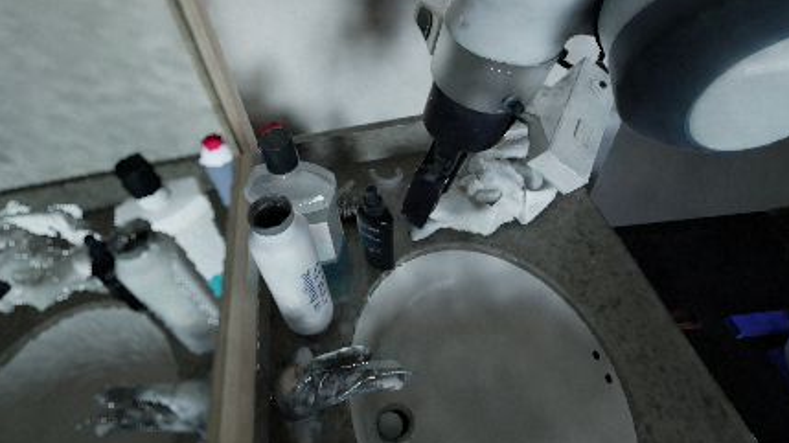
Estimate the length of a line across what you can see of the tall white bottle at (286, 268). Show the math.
Actual size ≈ 7.0 cm
Edges: (265, 280), (317, 253)
Size in the image = √((317 - 265)² + (280 - 253)²) = 59 px
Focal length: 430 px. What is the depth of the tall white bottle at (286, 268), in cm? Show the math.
Depth = focal length × actual size / size in the image = 430 × 7.0 / 59 = 51.0 cm
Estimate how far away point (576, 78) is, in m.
0.350
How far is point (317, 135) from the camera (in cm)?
81.3
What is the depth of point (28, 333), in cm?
21.2
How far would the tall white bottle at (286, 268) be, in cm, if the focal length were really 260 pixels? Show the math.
Depth = focal length × actual size / size in the image = 260 × 7.0 / 59 = 30.8 cm
